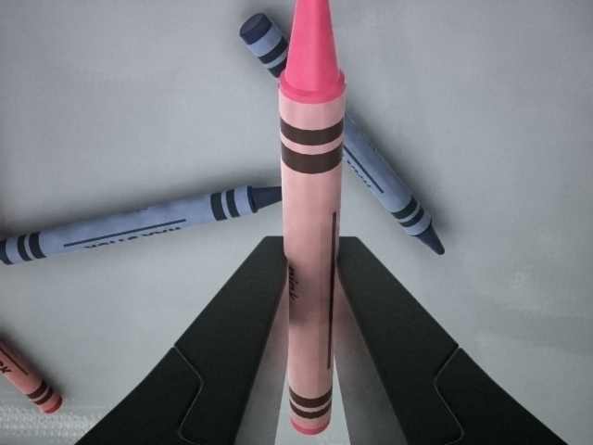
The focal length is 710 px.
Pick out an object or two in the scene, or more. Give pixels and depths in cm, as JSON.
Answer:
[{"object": "red crayon", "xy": [45, 395], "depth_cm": 26.1}, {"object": "pink crayon", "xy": [307, 103], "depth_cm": 8.4}, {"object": "blue crayon", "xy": [236, 197], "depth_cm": 20.0}]

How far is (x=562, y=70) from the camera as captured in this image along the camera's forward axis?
0.182 meters

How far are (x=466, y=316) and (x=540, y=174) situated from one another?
62 millimetres

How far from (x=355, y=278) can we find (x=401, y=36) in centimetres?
9.4

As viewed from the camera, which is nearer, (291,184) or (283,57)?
(291,184)

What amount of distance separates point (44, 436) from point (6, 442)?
1.7cm

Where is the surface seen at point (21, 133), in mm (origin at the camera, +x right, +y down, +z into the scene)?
(-75, -24, 193)

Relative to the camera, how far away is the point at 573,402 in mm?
277

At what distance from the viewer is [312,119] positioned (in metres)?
0.086

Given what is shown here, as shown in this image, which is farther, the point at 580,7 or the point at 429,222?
the point at 429,222

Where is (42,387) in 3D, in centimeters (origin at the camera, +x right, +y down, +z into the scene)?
(-9.3, 6.0, 25.9)

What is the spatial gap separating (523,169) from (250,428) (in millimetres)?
148

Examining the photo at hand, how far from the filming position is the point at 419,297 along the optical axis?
9.32 inches

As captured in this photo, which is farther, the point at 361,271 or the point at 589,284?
the point at 589,284

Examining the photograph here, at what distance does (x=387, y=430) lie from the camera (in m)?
0.076

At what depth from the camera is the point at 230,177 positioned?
8.00 inches

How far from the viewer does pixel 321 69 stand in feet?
0.271

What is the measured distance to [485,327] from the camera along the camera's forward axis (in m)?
0.247
